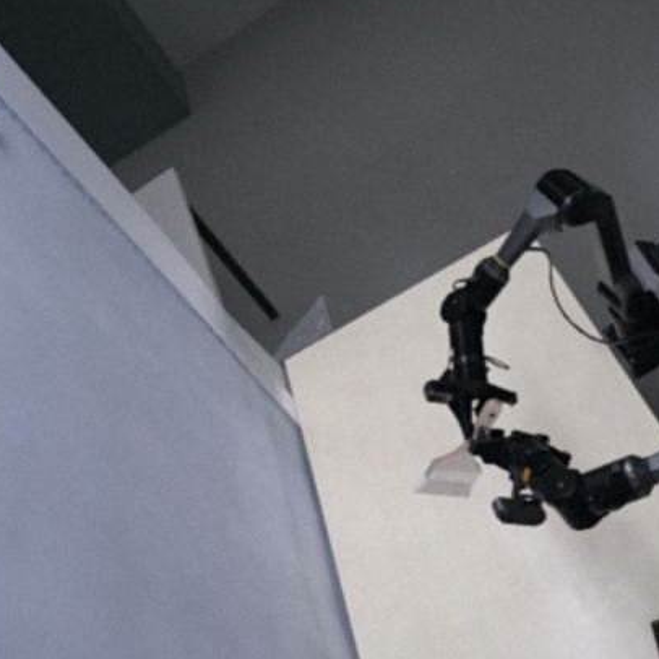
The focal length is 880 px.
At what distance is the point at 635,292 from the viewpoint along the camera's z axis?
155.1 centimetres

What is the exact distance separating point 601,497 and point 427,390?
411mm

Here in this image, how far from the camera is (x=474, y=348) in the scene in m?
1.437

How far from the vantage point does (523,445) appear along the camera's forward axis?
1.211 m

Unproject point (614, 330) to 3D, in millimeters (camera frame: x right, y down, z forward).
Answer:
(571, 1, 1720)

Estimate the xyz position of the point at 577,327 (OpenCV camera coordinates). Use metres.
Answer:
(0.505, -0.005, 1.756)

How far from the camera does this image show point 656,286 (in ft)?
3.779

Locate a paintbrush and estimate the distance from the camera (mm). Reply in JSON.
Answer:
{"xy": [460, 481], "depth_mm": 1453}

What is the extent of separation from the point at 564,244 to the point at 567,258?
0.258 feet

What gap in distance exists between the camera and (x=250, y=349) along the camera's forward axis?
206.4 centimetres

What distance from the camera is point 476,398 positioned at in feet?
4.667

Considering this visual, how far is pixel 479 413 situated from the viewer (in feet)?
4.659

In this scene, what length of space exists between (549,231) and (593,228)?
110mm

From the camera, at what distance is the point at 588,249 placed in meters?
3.033

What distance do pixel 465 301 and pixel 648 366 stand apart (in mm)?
454
